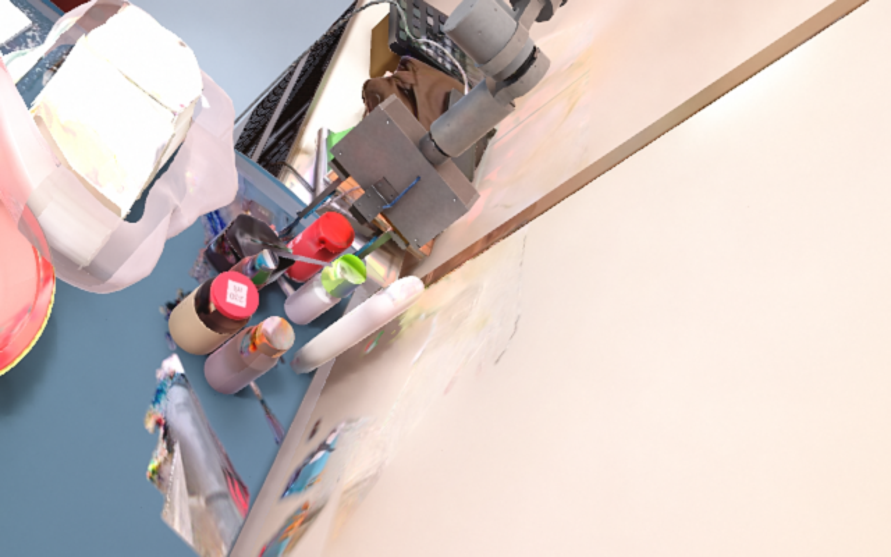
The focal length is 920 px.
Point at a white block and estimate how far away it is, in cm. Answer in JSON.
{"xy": [151, 49], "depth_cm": 93.6}
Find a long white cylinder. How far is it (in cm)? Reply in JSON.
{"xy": [379, 315], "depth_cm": 92.7}
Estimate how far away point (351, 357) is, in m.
1.087
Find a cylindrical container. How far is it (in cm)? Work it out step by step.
Position in the image: (240, 364)
Endpoints: (224, 344), (252, 381)
Size in the image = sqrt((252 - 224)^2 + (381 - 344)^2) = 46 px
Actual size ≈ 4.7 cm
Distance = focal length * actual size / size in the image = 920 * 4.7 / 46 = 94.0 cm
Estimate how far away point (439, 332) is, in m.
0.930
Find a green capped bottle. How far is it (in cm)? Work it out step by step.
Position in the image: (313, 290)
Endpoints: (299, 288), (319, 314)
Size in the image = sqrt((319 - 299)^2 + (314 - 288)^2) = 33 px
Actual size ≈ 3.8 cm
Distance = focal length * actual size / size in the image = 920 * 3.8 / 33 = 105.9 cm
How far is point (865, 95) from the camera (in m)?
0.619
